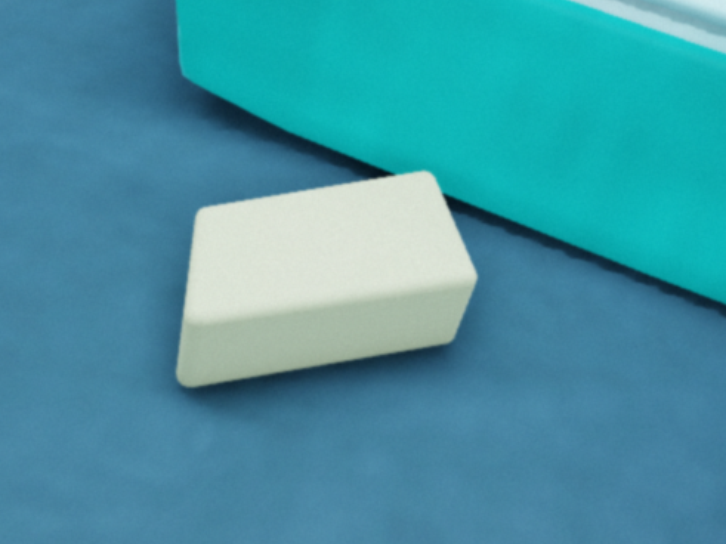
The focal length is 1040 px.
depth reading for the surface at (234, 82) = 19 centimeters
camera depth of the cream block at (266, 274) = 15 centimeters
distance from camera to the surface at (538, 49) = 17 centimeters
depth at the surface at (317, 237) = 16 centimeters
camera-to-surface at (349, 71) distance = 18 centimeters
the surface at (635, 130) depth (from camera) = 18 centimeters
